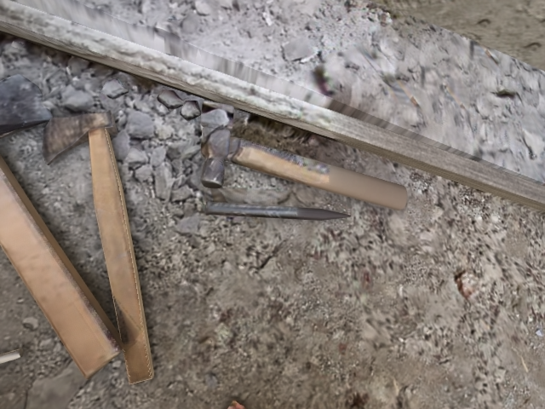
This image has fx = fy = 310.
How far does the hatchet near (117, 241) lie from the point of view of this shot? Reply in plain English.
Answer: Estimated at 34 cm.
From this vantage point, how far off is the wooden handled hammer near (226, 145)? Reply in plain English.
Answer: Roughly 37 cm from the viewpoint.
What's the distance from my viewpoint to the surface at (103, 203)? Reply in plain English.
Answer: The surface at (103, 203) sits about 34 cm away.
